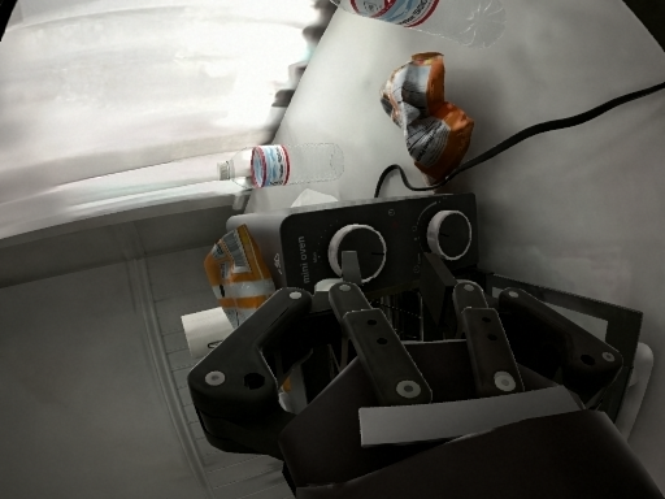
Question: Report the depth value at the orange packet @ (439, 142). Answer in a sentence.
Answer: The estimated depth of the orange packet @ (439, 142) from the camera is 281 mm.

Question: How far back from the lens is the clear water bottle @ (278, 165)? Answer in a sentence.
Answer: From the viewpoint of this photo, the clear water bottle @ (278, 165) is 456 mm away.

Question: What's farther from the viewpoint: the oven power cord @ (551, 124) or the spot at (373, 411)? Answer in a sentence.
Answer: Of the oven power cord @ (551, 124) and the spot at (373, 411), the one farther from the camera is the oven power cord @ (551, 124).

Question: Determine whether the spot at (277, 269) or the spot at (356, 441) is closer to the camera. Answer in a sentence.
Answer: Between the spot at (277, 269) and the spot at (356, 441), the lens is nearest to the spot at (356, 441).

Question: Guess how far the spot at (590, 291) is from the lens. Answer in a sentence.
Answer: Seen from the camera, the spot at (590, 291) lies at a depth of 218 mm.

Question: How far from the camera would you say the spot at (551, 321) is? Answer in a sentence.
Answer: The camera's distance to the spot at (551, 321) comes out to 100 mm.

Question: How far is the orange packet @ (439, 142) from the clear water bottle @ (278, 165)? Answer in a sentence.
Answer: The clear water bottle @ (278, 165) lies at a distance from the orange packet @ (439, 142) of about 248 mm.

